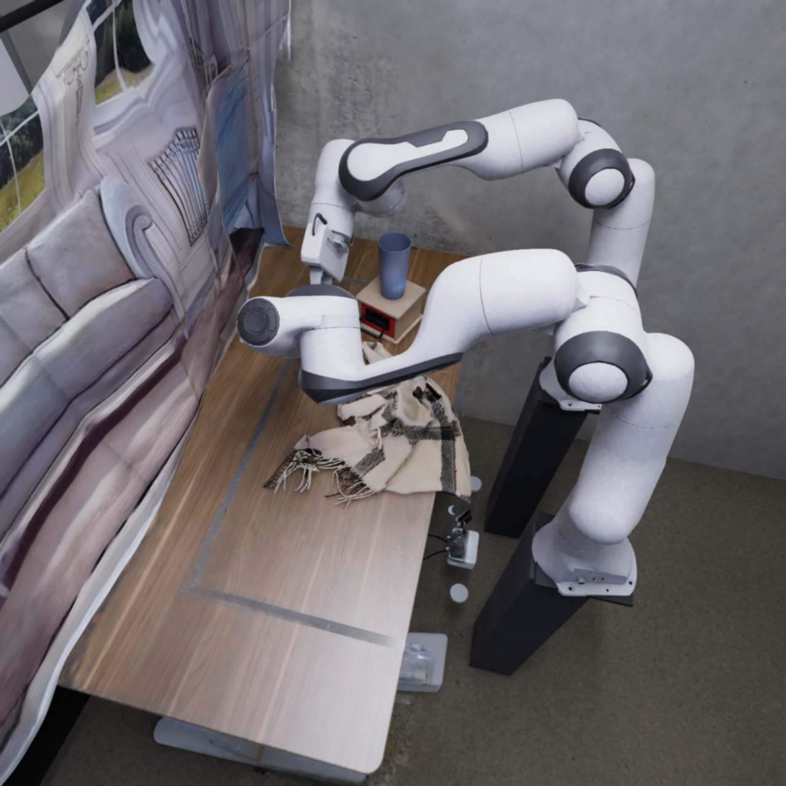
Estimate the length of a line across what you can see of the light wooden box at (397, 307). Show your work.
Physical size: about 18.4 cm
Edge pixels: (370, 282), (415, 324)
Size in the image = sqrt((415 - 370)^2 + (324 - 282)^2) = 62 px
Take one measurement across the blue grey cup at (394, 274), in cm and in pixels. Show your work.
Physical size: about 18.3 cm
Edge pixels: (394, 232), (394, 299)
Size in the image = 299 - 232 = 67 px
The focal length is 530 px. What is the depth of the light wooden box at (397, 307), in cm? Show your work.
Distance from the camera = focal length * physical size / size in the image = 530 * 18.4 / 62 = 157.3 cm
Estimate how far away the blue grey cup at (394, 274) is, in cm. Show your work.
Distance from the camera = focal length * physical size / size in the image = 530 * 18.3 / 67 = 144.8 cm
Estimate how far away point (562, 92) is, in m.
1.402
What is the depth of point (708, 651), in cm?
188.5
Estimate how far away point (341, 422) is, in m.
1.379
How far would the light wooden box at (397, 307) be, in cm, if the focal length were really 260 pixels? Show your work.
Distance from the camera = focal length * physical size / size in the image = 260 * 18.4 / 62 = 77.2 cm
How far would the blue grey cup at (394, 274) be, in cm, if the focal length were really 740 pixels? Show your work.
Distance from the camera = focal length * physical size / size in the image = 740 * 18.3 / 67 = 202.1 cm
